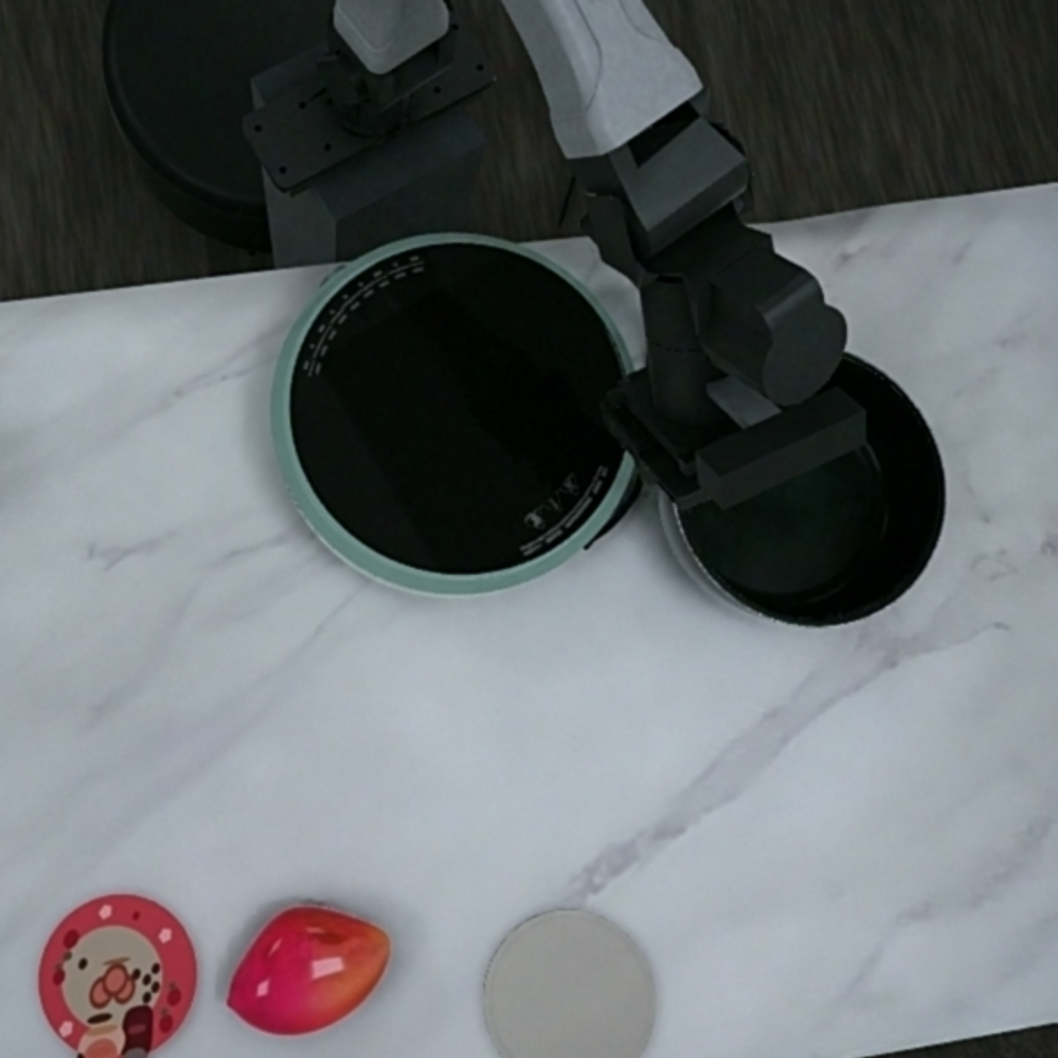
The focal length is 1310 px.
### Checking: how far is the round coaster at (598,986) from my camera right now? Use centimeters. Roughly is fine.
93 cm

### How far would I have to move to get from the induction cooker at (445,498) to the round coaster at (598,986) in a straight line? Use centimeters. Roughly is fine.
36 cm

### How wide must the gripper open to fit around the red round coaster at (134,963)? Use centimeters. Roughly is fine.
11 cm

### I want to know how far the induction cooker is from the camera. Use centimeters. Roughly is fine.
92 cm

